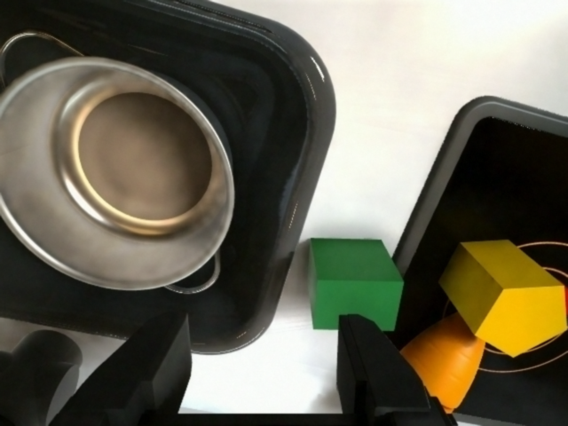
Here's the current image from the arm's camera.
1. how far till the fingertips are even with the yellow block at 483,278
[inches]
Something like 1.5in.
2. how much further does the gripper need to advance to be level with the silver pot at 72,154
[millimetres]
Estimated 115mm.
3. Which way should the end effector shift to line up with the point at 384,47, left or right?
For the point at 384,47, it's right.
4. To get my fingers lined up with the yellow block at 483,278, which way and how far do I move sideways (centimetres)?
It comes to 9.6cm to the right.
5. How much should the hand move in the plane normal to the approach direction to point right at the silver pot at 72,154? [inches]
The gripper should go 4.9in to the left and 2.1in up.
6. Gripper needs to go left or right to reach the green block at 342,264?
The answer is right.
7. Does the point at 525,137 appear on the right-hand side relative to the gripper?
Yes.
